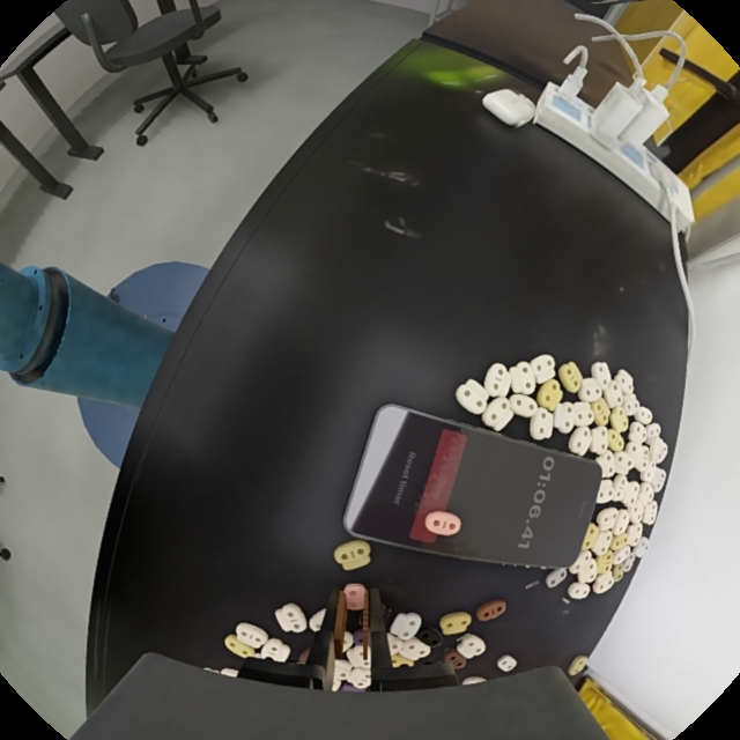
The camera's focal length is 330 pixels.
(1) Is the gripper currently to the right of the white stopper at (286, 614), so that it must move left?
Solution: yes
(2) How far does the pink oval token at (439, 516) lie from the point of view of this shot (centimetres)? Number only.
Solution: 16
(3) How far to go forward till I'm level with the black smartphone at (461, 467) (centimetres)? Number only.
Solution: 3
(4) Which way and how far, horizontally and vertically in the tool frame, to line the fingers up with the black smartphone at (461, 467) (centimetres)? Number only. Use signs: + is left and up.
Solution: (-6, 6)
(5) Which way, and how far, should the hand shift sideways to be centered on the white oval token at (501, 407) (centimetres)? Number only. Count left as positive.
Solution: -8
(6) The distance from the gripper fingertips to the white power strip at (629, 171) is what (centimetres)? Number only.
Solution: 43
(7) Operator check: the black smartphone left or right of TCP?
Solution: right
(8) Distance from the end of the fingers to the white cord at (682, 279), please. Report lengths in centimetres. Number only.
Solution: 38
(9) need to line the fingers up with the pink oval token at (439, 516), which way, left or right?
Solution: right
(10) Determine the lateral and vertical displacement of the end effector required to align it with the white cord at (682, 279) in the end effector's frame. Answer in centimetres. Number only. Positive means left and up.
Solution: (-31, 21)
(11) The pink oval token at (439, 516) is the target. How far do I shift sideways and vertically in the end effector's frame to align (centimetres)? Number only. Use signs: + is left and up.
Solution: (-4, 4)
